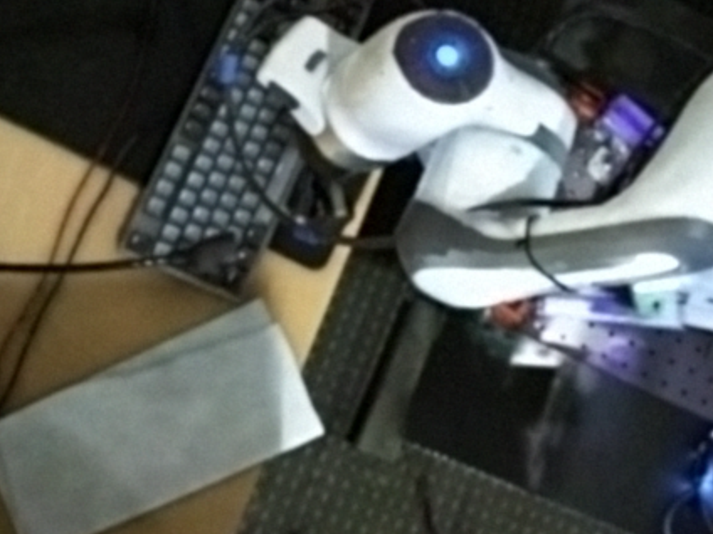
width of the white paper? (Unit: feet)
0.5

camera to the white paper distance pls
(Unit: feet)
4.0

